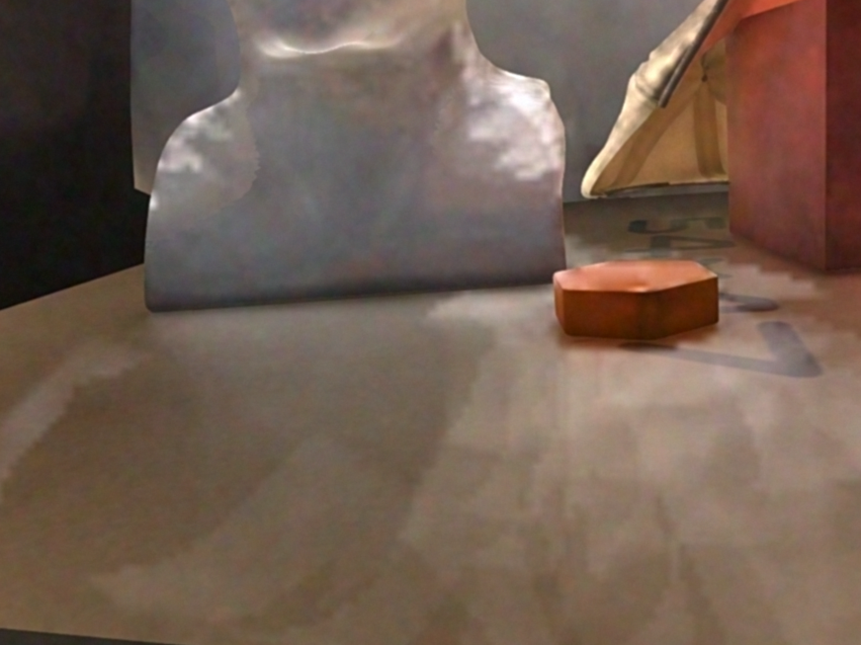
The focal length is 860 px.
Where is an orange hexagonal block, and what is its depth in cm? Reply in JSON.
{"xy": [649, 315], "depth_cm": 24.9}
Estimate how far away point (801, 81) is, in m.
0.319
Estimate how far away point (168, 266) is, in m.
0.358
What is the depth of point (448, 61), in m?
0.365
